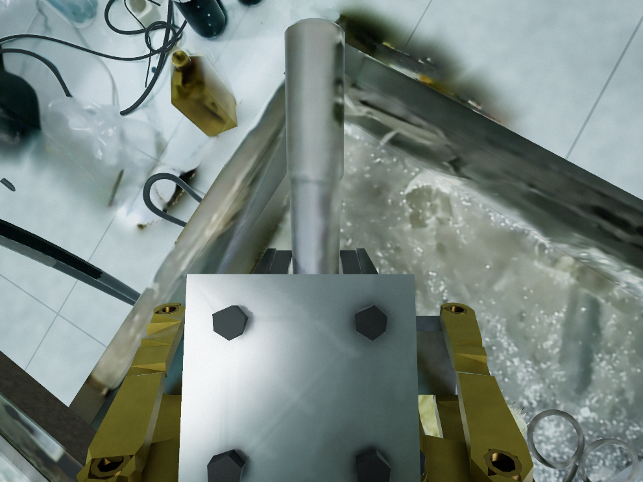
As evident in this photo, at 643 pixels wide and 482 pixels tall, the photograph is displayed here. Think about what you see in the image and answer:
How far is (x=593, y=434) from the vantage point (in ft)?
0.79

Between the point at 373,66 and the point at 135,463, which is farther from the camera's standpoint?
the point at 373,66

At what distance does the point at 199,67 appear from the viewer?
75.9 centimetres

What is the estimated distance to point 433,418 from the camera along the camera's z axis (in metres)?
0.24

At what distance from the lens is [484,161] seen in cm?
22.4

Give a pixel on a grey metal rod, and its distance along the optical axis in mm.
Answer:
(309,185), 183 mm

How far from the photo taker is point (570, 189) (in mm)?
209

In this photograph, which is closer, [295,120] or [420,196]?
[295,120]

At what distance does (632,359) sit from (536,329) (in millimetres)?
55

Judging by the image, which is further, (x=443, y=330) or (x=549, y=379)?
(x=549, y=379)

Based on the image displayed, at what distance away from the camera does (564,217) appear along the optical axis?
222 millimetres

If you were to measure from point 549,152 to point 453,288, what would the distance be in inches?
3.77

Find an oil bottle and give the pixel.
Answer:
(215, 98)

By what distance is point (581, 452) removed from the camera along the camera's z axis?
23.6 cm

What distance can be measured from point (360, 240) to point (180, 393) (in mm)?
168

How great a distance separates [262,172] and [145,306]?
10.2cm

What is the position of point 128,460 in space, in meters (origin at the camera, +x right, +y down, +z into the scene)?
(-0.033, 0.037, 0.070)

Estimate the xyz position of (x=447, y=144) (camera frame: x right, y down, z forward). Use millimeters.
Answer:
(70, -54, 230)

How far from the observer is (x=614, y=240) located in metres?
0.21

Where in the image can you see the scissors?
(583, 453)
